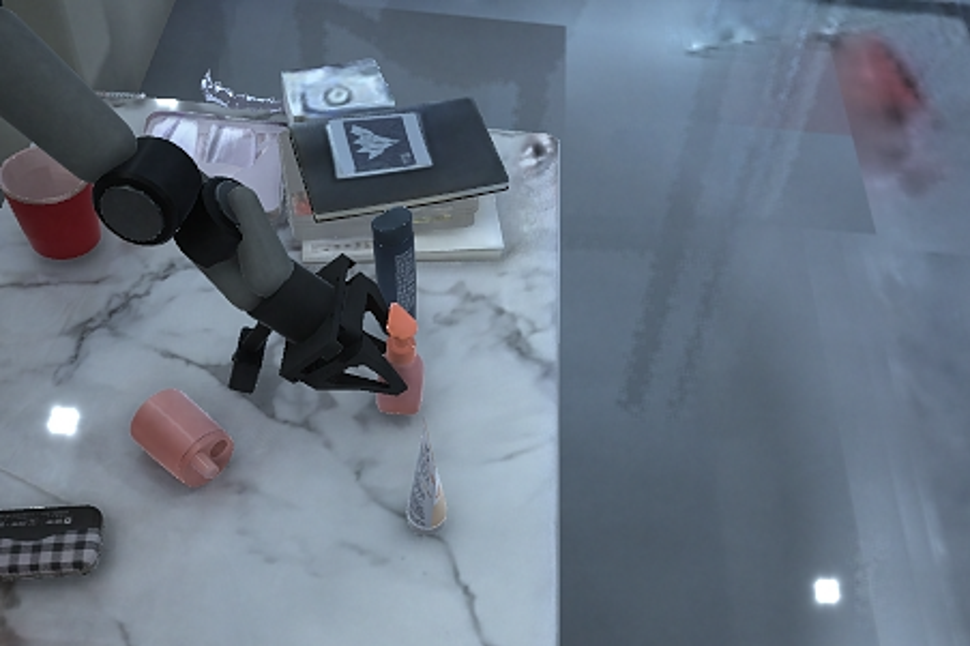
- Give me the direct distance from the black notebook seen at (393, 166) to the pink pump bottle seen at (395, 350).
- 27.3 cm
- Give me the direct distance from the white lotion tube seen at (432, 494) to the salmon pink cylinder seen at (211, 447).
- 19.2 cm
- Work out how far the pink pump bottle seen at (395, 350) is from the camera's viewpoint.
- 92.5 cm
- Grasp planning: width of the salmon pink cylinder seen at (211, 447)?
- 5.4 cm
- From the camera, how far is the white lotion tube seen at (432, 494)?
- 85.5 cm
